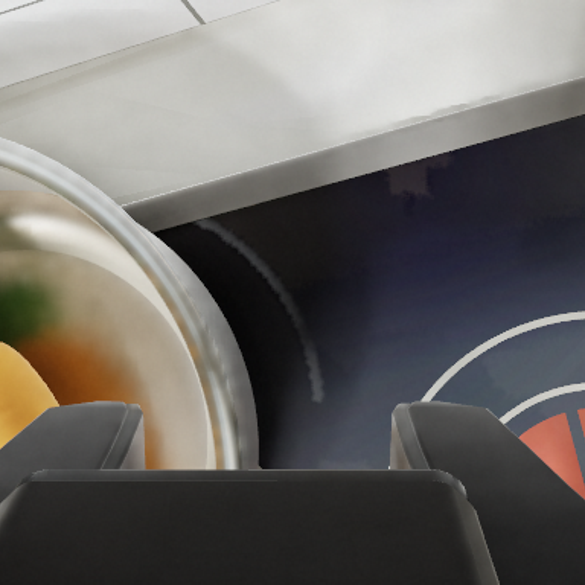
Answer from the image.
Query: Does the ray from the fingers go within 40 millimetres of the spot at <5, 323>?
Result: nope
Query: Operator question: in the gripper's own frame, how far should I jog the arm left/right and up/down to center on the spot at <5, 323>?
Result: Move 2.4 inches left and 0.5 inches down.
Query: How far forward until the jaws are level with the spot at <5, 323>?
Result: Something like 3.3 inches.
